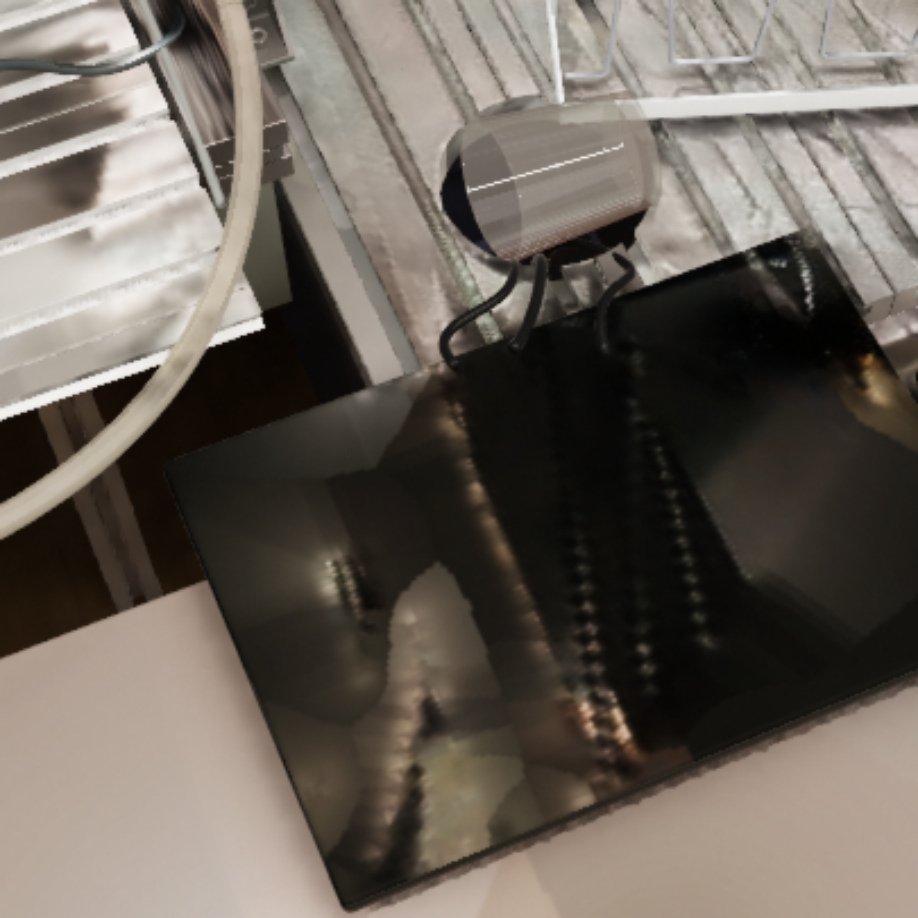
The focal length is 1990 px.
[request] Could you tell me the width of the clear cup, in inches? Reply in plain English.
[reply] About 2.4 inches, judging by the image.
[request] What's the distance to the grey dish rack at column 717, row 103 from the camera position, in inches? Reply in plain English.
[reply] The camera is 37.6 inches from the grey dish rack at column 717, row 103.
[request] please estimate depth for the clear cup
(in inches) Reply in plain English.
[reply] Close to 35.8 inches.
[request] Checking: how far is the laptop at column 359, row 554 from my camera right now, in inches? Reply in plain English.
[reply] 33.2 inches from the camera.
